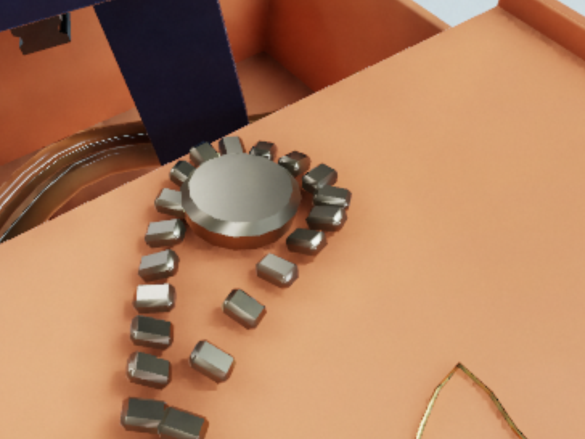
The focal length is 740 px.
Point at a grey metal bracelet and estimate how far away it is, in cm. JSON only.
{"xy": [222, 213], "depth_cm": 15.0}
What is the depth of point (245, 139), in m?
0.176
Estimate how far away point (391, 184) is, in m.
0.169
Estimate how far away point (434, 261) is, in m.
0.156
